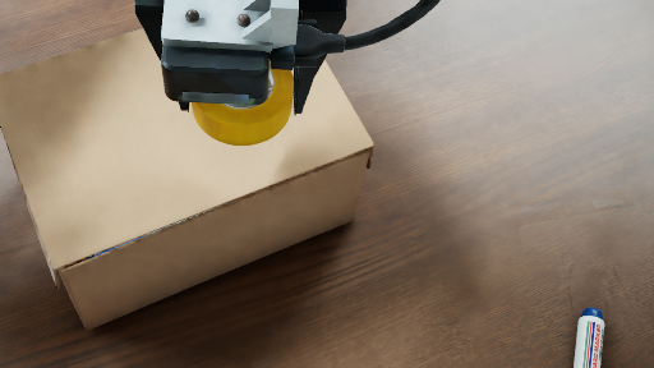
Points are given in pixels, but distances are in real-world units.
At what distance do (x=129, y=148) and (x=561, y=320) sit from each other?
0.300 meters

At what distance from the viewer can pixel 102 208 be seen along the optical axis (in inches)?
19.70

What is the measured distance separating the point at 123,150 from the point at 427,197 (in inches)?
8.79

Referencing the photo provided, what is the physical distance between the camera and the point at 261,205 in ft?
1.740

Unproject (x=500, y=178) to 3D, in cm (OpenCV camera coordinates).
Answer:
(12.4, -0.4, 64.8)

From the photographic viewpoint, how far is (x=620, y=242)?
0.628 m

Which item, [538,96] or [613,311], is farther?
[538,96]

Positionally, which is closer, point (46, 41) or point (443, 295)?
point (443, 295)

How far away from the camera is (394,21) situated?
0.365 m

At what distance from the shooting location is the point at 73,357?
56.2cm

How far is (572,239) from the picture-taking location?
2.054 feet

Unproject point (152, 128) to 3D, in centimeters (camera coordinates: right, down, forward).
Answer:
(-10.2, -3.3, 52.8)

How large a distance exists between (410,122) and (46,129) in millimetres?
268

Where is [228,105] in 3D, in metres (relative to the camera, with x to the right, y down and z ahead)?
(-0.050, -0.040, 0.459)

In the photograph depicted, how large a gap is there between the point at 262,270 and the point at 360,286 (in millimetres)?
66

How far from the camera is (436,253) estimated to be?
0.614 metres

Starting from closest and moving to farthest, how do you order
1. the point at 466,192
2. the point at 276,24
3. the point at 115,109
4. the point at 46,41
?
the point at 276,24 < the point at 115,109 < the point at 466,192 < the point at 46,41

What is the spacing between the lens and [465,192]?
0.640 metres

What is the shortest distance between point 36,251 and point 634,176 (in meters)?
0.423

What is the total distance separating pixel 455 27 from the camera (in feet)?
2.350

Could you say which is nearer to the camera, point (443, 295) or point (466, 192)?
point (443, 295)

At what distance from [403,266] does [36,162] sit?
246 mm

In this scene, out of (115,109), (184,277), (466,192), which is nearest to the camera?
(115,109)
